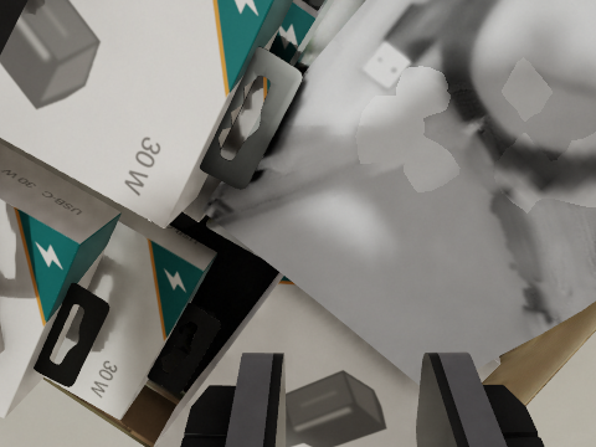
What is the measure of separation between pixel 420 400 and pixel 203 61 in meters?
0.144

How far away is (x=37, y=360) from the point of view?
0.282 m

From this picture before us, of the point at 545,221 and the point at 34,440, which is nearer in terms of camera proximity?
the point at 545,221

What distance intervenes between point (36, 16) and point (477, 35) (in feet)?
0.477

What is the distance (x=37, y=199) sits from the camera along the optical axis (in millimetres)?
258

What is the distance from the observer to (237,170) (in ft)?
0.772

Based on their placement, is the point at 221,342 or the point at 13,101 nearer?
the point at 13,101

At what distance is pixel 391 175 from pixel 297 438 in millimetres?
144

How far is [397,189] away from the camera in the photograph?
236 mm

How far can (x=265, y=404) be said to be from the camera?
0.093m

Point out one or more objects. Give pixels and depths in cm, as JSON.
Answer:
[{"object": "charger box", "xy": [61, 262], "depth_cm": 25.1}]

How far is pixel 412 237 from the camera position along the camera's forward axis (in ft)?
0.792

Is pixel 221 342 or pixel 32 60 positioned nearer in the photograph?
pixel 32 60

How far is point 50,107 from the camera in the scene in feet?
0.752

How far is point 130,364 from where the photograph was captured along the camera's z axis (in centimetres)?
30.9

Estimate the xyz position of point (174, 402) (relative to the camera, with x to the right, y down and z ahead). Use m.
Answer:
(-0.071, 0.104, 0.376)

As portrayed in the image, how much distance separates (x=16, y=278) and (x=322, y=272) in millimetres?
121

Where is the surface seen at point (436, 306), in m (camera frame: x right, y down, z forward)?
(0.054, 0.032, 0.250)
